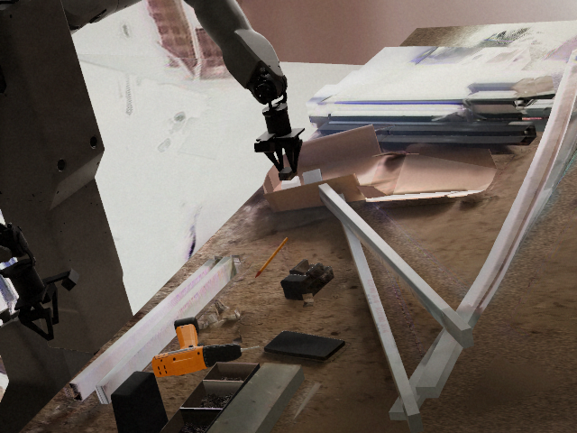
**Is the long whitish profile at pixel [550, 170] more distant from the camera than 7 m?**
no

**Distance of the white profile bar at pixel [213, 288] from the lens? [m]**
around 4.27 m

**What's the length of the vector from the long whitish profile at pixel [550, 170] to the point at [512, 117]? [m]**
around 0.37 m

**in the picture how much farther away the point at [512, 117] is than the long grey-green slab at pixel [276, 393]
[m]**
around 0.96 m

